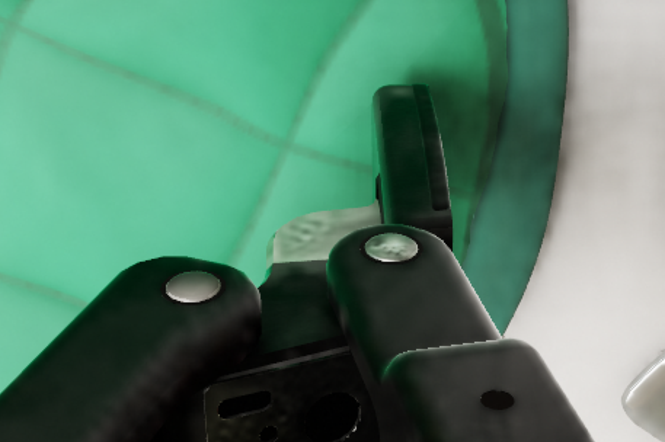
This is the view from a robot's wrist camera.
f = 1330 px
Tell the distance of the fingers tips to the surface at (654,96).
1.9 cm.
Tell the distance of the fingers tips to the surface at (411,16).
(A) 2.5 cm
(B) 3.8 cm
(A)
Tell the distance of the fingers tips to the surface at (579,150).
1.4 cm.
